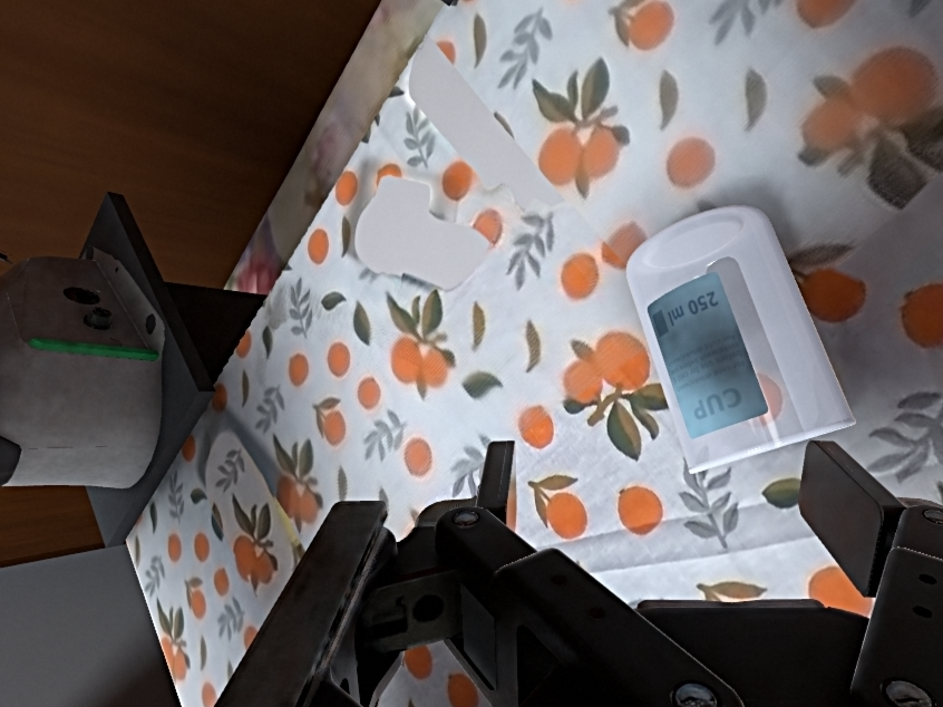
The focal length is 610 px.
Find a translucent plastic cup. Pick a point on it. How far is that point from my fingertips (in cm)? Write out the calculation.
Where the fingertips would meet: pixel (654, 458), depth ≈ 17.3 cm
Translucent plastic cup: pixel (726, 400), depth ≈ 19.0 cm
Ahead = object depth - fingertip depth = 19.0 - 17.3 = 1.7 cm
Right of the fingertips ≈ 2.5 cm
Down from the fingertips ≈ -1.5 cm
Total distance = sqrt(ahead^2 + right^2 + down^2) = sqrt(1.7^2 + 2.5^2 + (-1.5)^2) = 3.4 cm
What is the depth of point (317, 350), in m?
0.39
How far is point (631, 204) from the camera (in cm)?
27.1
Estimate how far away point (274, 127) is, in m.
0.86
